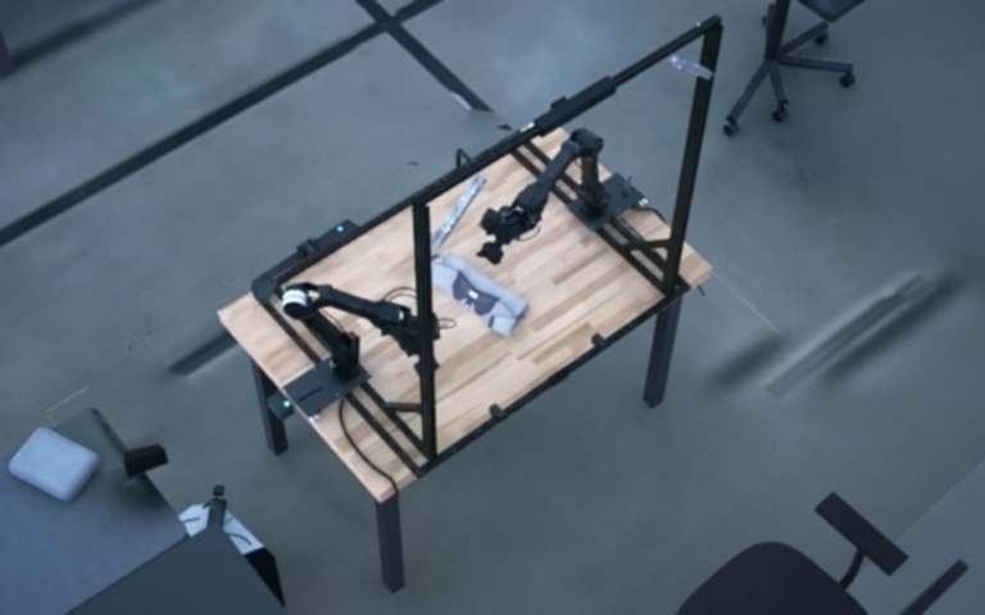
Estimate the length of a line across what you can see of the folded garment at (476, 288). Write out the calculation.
True size: about 10.7 cm
Endpoints: (465, 306), (486, 275)
Size in pixels = sqrt((486 - 465)^2 + (306 - 275)^2) = 37 px
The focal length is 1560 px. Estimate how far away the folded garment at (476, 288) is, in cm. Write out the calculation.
Distance from the camera = focal length * true size / size in pixels = 1560 * 10.7 / 37 = 451.1 cm
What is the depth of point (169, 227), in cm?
558.5
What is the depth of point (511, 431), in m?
5.108
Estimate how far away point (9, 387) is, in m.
5.180
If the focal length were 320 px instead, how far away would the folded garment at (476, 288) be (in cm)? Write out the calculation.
Distance from the camera = focal length * true size / size in pixels = 320 * 10.7 / 37 = 92.5 cm
